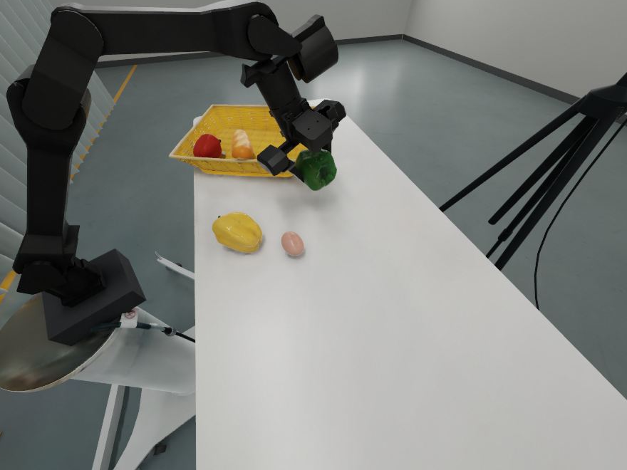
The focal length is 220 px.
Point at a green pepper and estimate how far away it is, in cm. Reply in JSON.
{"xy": [318, 176], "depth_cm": 45.9}
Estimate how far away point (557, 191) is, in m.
0.576
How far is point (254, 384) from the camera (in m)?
0.341
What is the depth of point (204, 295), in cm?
43.2
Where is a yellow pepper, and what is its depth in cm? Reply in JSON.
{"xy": [245, 235], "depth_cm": 45.3}
